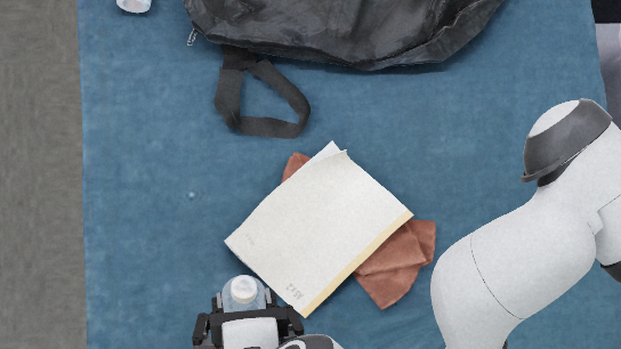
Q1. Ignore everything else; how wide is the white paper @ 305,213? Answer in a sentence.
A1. The real width of the white paper @ 305,213 is roughly 0.20 metres.

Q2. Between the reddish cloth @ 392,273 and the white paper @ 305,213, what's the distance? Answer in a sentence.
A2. The white paper @ 305,213 lies at a distance from the reddish cloth @ 392,273 of about 0.14 metres.

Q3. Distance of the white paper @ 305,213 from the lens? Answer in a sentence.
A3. In this image, the depth of the white paper @ 305,213 is roughly 2.96 metres.

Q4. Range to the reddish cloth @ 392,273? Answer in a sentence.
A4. The range from the camera to the reddish cloth @ 392,273 is 2.95 metres.

